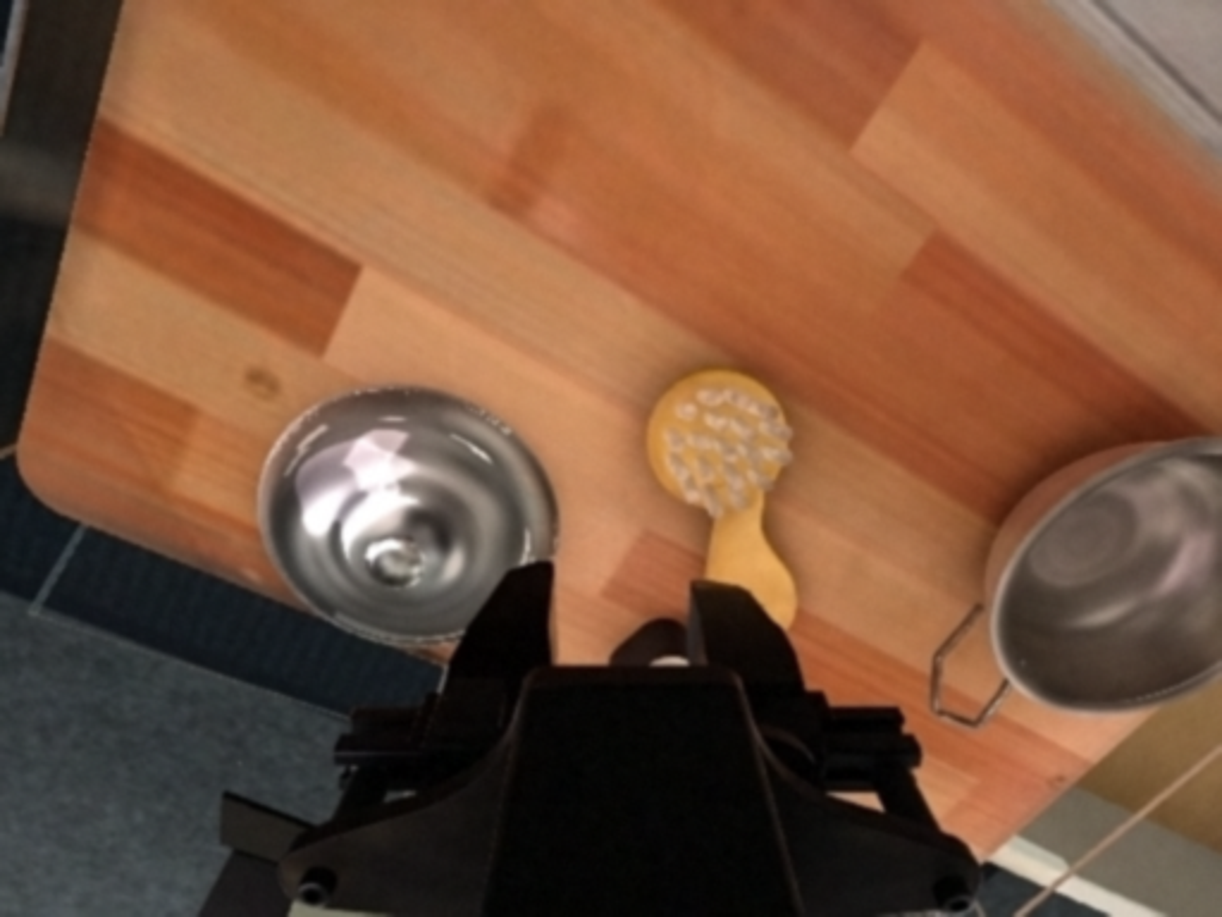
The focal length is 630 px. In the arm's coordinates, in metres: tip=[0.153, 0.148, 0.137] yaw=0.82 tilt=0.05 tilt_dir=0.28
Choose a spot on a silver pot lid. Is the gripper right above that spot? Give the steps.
Silver pot lid: at (452, 485)
Spot straight below the gripper: (612, 514)
Offset right in the image ≈ -0.046 m
Offset up in the image ≈ 0.016 m
Image right, in the arm's axes = (cos(yaw), sin(yaw)) = (cos(0.82), sin(0.82)) = (0.682, 0.731)
Image up, in the arm's axes = (-sin(yaw), cos(yaw)) = (-0.731, 0.682)
Move = offset right · image right + offset up · image up = -0.046 · (0.682, 0.731) + 0.016 · (-0.731, 0.682) = (-0.043, -0.023) m
Target = tip + move = (0.153, 0.148) + (-0.043, -0.023) = (0.110, 0.125) m
Length of the move = √((-0.043)² + (-0.023)²) = 0.049 m
Lined up (within 0.02 m)? 0.049 ≥ 0.02, so no
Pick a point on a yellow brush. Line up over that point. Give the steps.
Yellow brush: at (705, 457)
Spot straight below the gripper: (612, 514)
Offset right in the image ≈ 0.025 m
Offset up in the image ≈ 0.025 m
Image right, in the arm's axes = (cos(yaw), sin(yaw)) = (cos(0.82), sin(0.82)) = (0.682, 0.731)
Image up, in the arm's axes = (-sin(yaw), cos(yaw)) = (-0.731, 0.682)
Move = offset right · image right + offset up · image up = 0.025 · (0.682, 0.731) + 0.025 · (-0.731, 0.682) = (-0.001, 0.035) m
Target = tip + move = (0.153, 0.148) + (-0.001, 0.035) = (0.152, 0.183) m
Length of the move = √((-0.001)² + 0.035²) = 0.035 m
Lined up to begin with (within 0.02 m)? 0.035 ≥ 0.02, so no
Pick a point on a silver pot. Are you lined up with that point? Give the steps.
Silver pot: at (1144, 636)
Spot straight below the gripper: (612, 514)
Offset right in the image ≈ 0.177 m
Offset up in the image ≈ -0.044 m
Image right, in the arm's axes = (cos(yaw), sin(yaw)) = (cos(0.82), sin(0.82)) = (0.682, 0.731)
Image up, in the arm's axes = (-sin(yaw), cos(yaw)) = (-0.731, 0.682)
Move = offset right · image right + offset up · image up = 0.177 · (0.682, 0.731) + (-0.044) · (-0.731, 0.682) = (0.153, 0.099) m
Target = tip + move = (0.153, 0.148) + (0.153, 0.099) = (0.306, 0.247) m
Length of the move = √(0.153² + 0.099²) = 0.182 m
Lined up (within 0.02 m)? 0.182 ≥ 0.02, so no
